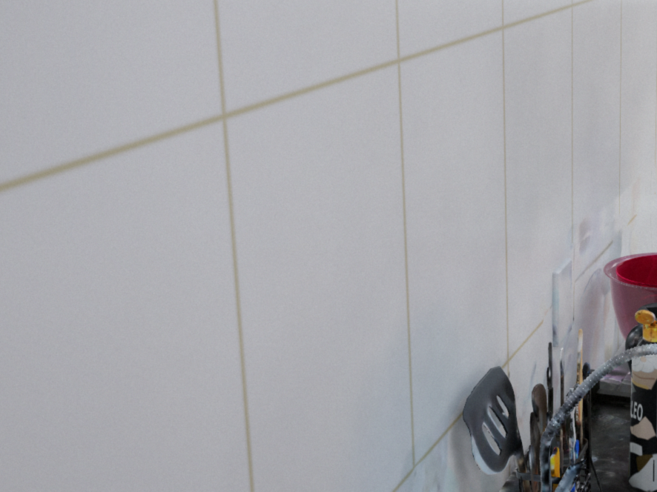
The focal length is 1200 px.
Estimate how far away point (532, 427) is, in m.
1.590
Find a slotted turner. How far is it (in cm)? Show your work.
Location: (483, 390)
Opposite edges: (483, 376), (499, 472)
Span in the image = sqrt((499 - 483)**2 + (472 - 376)**2) = 97 px
Actual span ~ 12.4 cm
Distance from the camera = focal length * actual span / span in the image = 1200 * 12.4 / 97 = 153.4 cm
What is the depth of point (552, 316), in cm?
187.2
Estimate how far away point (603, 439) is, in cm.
191.9
